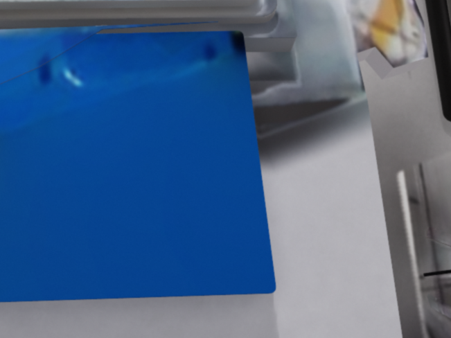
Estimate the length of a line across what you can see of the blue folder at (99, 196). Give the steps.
True span: about 13.4 cm
Edge pixels: (94, 25), (103, 299)
Apparent span = sqrt((103 - 94)^2 + (299 - 25)^2) = 274 px
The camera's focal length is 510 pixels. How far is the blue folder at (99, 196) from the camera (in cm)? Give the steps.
Distance = focal length * true span / apparent span = 510 * 13.4 / 274 = 24.9 cm
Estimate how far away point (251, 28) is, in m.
0.275
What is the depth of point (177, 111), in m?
0.252
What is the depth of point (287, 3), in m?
0.280
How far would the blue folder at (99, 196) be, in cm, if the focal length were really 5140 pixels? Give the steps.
Distance = focal length * true span / apparent span = 5140 * 13.4 / 274 = 251.4 cm
